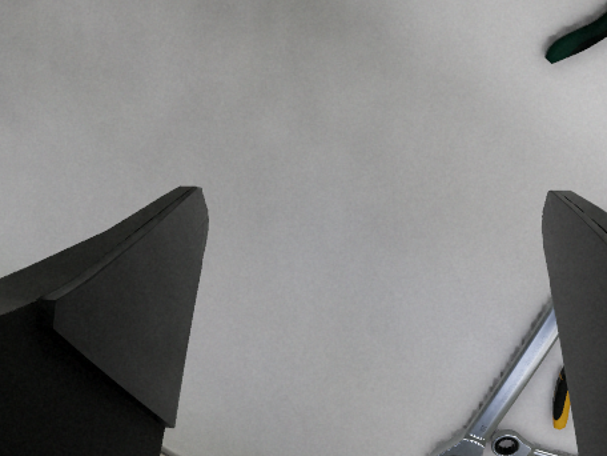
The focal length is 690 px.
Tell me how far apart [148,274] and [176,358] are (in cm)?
2.5

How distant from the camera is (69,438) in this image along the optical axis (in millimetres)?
97

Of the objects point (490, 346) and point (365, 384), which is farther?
point (365, 384)

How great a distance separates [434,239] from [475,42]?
0.13m

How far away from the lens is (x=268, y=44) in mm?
408

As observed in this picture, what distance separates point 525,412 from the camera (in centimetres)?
46.3

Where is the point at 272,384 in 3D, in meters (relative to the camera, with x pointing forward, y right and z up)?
(0.497, -0.024, -0.115)

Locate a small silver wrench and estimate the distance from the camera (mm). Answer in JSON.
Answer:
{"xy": [518, 451], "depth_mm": 467}

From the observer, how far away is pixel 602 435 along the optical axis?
111 mm

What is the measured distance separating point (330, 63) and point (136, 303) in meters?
0.31

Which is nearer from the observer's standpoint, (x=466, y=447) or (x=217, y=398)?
(x=466, y=447)

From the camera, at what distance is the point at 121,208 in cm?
47.2

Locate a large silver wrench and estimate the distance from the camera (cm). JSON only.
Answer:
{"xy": [515, 382], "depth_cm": 44.4}

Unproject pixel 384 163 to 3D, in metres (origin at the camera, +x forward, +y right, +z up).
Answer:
(0.419, 0.050, 0.040)

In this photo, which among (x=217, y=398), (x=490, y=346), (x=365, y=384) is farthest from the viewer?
(x=217, y=398)

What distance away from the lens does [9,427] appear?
0.264 ft

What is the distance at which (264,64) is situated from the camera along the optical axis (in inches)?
16.27

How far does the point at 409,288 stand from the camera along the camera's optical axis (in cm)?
44.6

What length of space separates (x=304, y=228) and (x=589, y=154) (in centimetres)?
18.7
